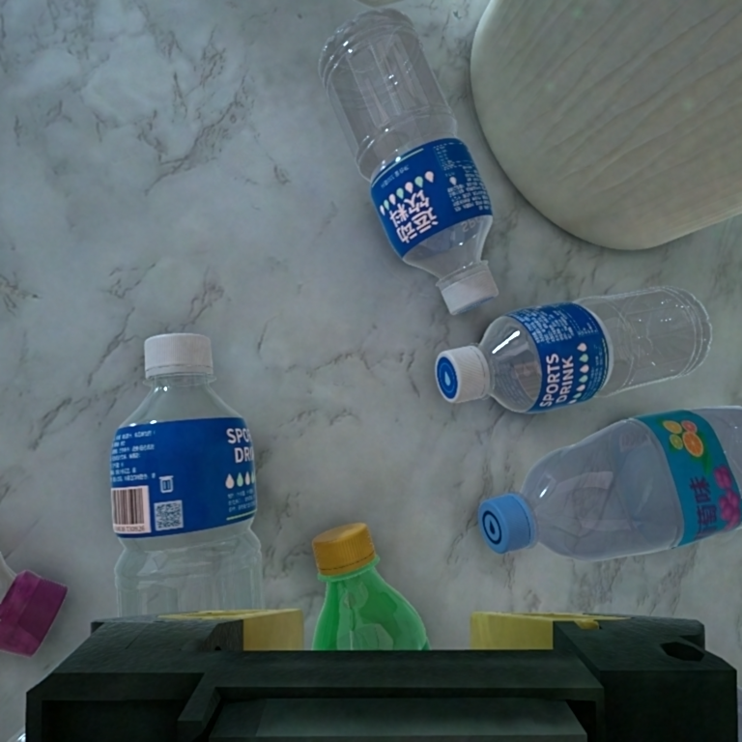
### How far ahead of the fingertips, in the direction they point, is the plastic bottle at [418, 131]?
13.0 cm

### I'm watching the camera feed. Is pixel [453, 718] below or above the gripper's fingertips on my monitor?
below

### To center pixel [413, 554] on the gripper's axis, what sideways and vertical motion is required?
right by 2.0 cm and down by 3.2 cm

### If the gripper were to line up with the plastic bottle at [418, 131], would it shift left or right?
right

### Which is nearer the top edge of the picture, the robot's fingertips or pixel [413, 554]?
pixel [413, 554]

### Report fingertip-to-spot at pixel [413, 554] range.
16.3 cm

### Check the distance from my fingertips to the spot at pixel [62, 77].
32.9 cm

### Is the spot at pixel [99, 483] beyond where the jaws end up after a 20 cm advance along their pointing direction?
no

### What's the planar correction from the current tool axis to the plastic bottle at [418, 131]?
right by 2.0 cm and up by 20.6 cm

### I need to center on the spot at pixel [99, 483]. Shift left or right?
left

